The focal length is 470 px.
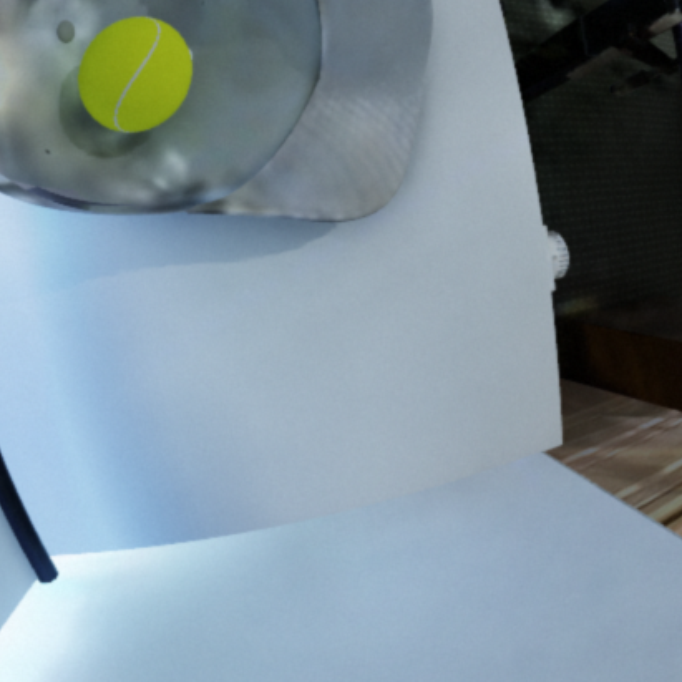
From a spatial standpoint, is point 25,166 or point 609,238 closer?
point 25,166

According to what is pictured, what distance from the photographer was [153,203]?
0.731ft

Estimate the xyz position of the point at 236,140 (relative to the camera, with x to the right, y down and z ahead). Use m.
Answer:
(-0.060, -0.108, 0.236)

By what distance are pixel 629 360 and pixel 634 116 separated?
80.1 centimetres

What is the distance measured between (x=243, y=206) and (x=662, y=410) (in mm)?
860

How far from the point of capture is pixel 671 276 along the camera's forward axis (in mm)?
1223

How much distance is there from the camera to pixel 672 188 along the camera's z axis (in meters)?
1.178

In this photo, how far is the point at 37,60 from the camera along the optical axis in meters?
0.181

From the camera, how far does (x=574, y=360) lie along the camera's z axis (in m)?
1.178

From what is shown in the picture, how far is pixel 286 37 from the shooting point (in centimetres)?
22.6

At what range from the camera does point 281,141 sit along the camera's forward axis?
0.229 m

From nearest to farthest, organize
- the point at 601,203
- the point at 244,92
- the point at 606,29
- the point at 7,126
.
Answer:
the point at 7,126 → the point at 244,92 → the point at 606,29 → the point at 601,203

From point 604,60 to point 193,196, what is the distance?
552mm

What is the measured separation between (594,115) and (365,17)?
4.053 feet

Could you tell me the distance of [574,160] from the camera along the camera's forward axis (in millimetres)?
1107

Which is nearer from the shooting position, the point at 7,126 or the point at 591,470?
the point at 7,126

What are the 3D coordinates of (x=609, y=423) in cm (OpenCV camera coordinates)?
(49.8, 16.6, 76.3)
